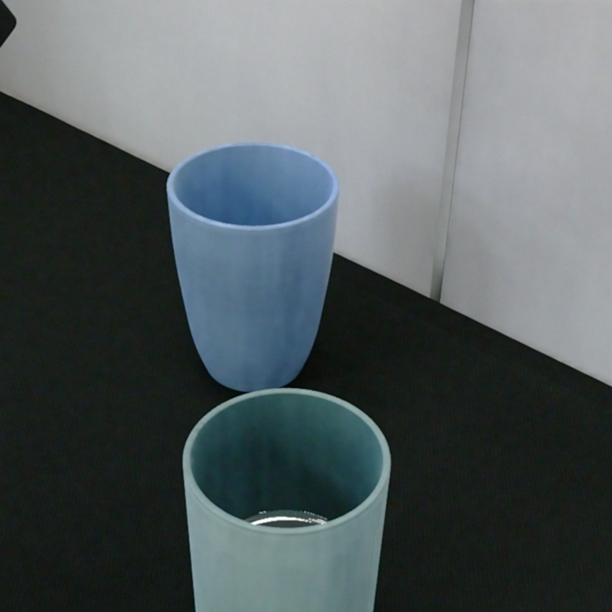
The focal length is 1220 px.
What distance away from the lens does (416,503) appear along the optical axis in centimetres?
54.6

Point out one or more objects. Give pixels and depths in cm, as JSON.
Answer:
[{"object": "blue cup", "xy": [267, 252], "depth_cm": 53.7}, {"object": "pale teal cup", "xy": [316, 513], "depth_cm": 47.7}]

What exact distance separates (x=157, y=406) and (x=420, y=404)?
0.423 feet

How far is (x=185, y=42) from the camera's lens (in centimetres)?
72.4

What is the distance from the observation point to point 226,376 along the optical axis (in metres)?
0.60

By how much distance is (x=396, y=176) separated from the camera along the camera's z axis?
0.65 m

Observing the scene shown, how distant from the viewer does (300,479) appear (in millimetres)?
469

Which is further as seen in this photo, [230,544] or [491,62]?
[491,62]

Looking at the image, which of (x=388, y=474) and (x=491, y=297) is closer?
(x=388, y=474)

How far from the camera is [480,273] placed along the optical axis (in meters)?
0.64

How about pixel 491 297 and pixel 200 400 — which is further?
pixel 491 297

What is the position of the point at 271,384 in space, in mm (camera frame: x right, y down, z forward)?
(-17, 38, 599)

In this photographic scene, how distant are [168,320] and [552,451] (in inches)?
8.36

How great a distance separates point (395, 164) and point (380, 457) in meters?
0.26

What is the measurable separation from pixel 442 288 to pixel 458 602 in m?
0.21

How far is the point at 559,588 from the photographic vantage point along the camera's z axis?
509 millimetres

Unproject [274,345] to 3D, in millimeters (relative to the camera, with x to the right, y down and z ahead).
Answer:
(-15, 19, 576)

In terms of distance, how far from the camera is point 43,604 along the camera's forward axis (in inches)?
19.56
